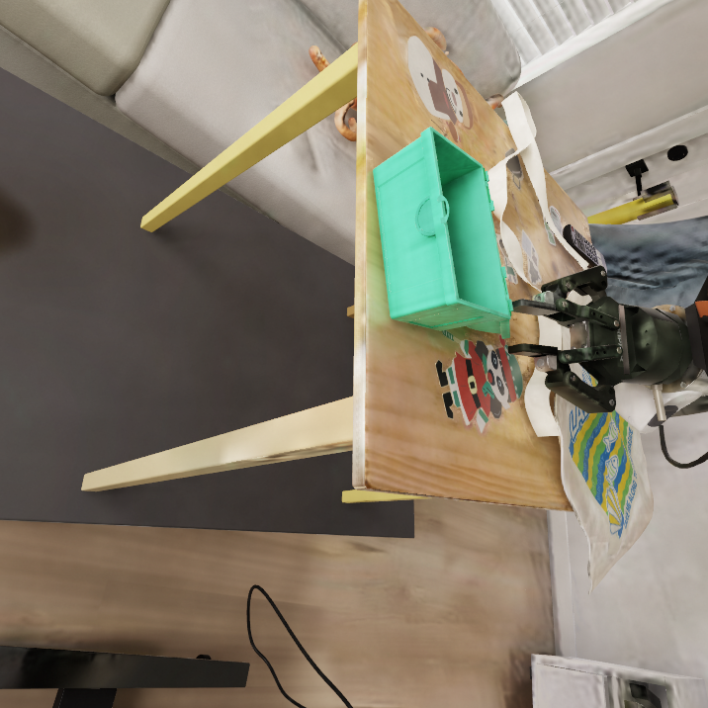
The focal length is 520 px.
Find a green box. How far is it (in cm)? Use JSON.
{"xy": [438, 206], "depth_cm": 36.6}
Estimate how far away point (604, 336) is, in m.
0.47
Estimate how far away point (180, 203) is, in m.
0.78
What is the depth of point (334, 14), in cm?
136.8
